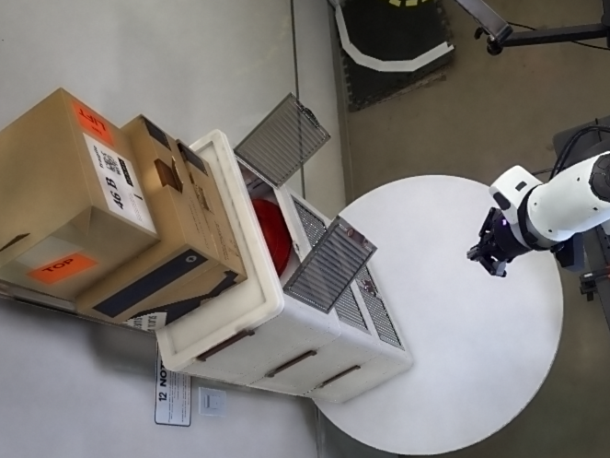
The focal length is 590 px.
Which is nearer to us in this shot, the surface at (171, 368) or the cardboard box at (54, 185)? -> The cardboard box at (54, 185).
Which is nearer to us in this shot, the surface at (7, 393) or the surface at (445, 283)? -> The surface at (7, 393).
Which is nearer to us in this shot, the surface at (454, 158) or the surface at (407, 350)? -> The surface at (407, 350).
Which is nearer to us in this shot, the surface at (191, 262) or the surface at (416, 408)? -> The surface at (191, 262).
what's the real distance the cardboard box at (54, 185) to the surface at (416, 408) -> Roughly 4.1 ft.
